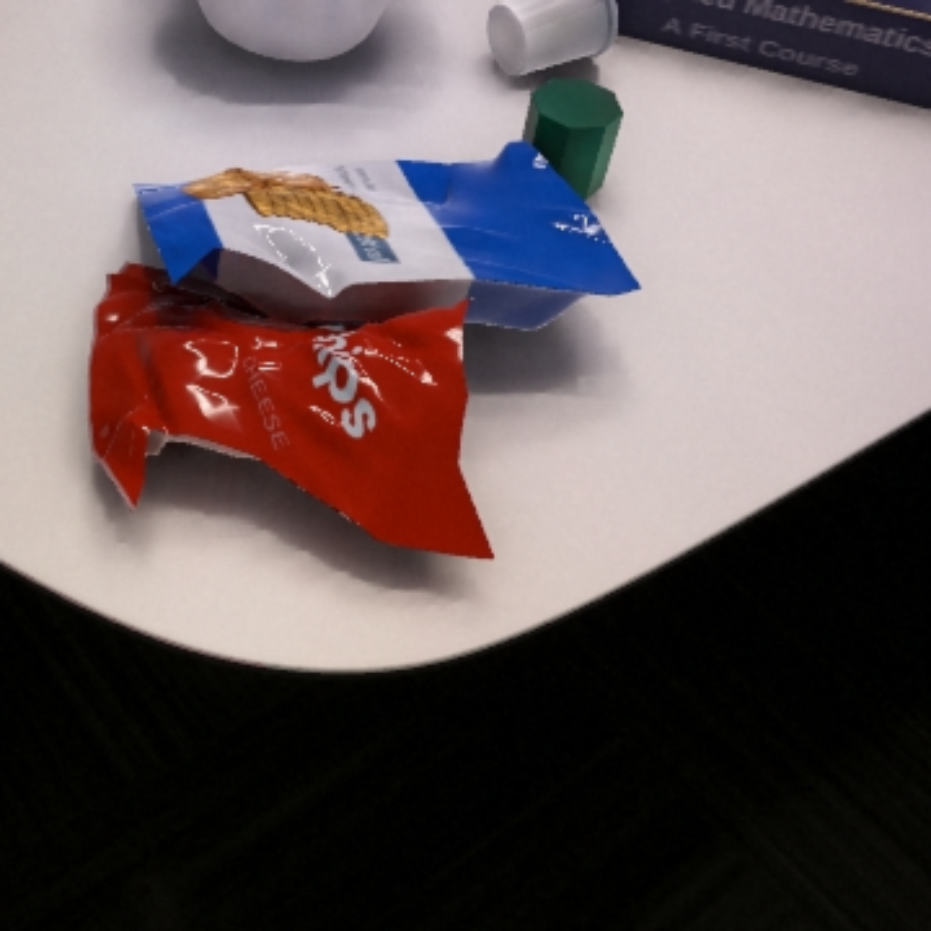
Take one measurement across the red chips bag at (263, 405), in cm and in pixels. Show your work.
Actual size ≈ 13.0 cm
Endpoints: (88, 387), (462, 427)
Size in pixels = √((462 - 88)² + (427 - 387)²) = 376 px
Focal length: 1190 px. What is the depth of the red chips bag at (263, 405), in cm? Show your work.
Distance = focal length · actual size / size in pixels = 1190 · 13.0 / 376 = 41.1 cm
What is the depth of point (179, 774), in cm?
117.8
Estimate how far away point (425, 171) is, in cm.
51.3
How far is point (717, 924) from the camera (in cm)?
110.7
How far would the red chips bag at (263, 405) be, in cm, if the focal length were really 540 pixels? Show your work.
Distance = focal length · actual size / size in pixels = 540 · 13.0 / 376 = 18.7 cm
